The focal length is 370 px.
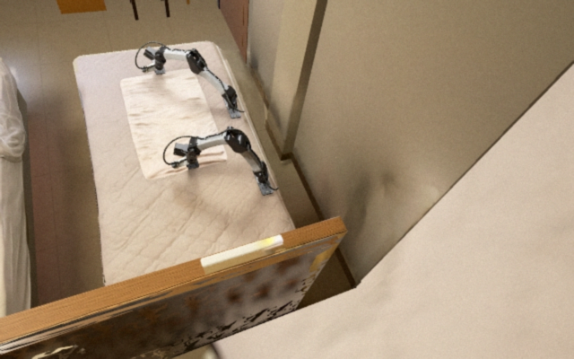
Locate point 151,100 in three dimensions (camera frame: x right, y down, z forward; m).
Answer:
(-0.896, -0.524, 2.430)

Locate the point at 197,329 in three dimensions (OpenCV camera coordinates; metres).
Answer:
(-0.450, 0.758, 1.858)

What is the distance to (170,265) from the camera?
6.182ft

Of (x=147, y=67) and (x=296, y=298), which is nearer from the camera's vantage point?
(x=296, y=298)

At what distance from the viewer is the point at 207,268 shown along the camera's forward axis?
1250 mm

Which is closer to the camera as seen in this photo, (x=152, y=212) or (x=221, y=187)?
(x=152, y=212)

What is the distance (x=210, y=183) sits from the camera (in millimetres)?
2177

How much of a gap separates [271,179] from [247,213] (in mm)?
289

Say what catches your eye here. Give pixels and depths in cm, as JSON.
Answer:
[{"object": "white duvet", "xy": [17, 144], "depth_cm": 228.9}]

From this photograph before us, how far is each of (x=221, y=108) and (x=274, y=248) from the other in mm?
1447

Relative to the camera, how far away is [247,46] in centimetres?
347.5

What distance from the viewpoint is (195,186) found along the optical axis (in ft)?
7.059

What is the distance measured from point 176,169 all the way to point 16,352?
1.196m

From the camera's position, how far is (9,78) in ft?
8.095

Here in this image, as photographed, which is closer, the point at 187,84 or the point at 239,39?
the point at 187,84

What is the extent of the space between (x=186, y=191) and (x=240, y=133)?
1.635 ft

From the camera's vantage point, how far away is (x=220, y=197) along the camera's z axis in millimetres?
2139

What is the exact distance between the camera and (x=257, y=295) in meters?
2.040
